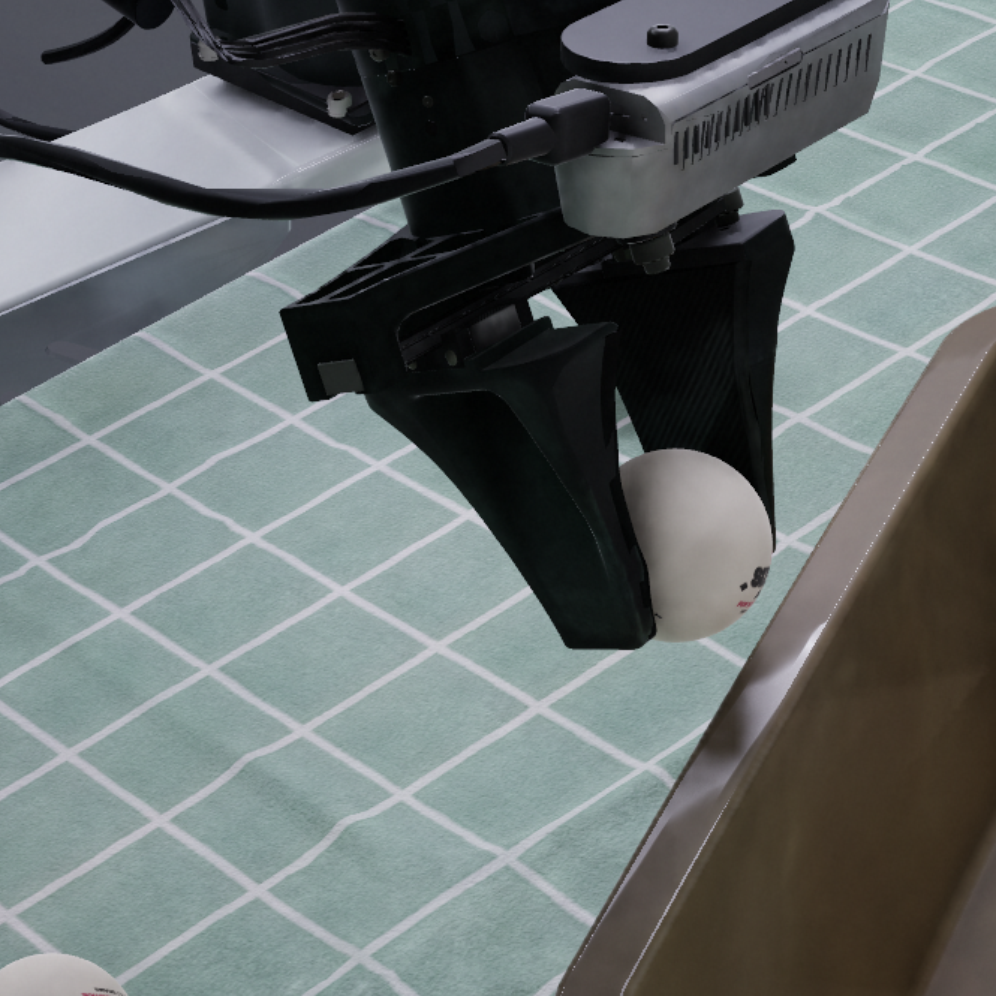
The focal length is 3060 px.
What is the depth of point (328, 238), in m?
1.02
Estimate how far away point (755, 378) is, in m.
0.64
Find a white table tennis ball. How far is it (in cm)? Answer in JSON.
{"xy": [715, 550], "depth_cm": 61.6}
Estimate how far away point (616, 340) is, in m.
0.59
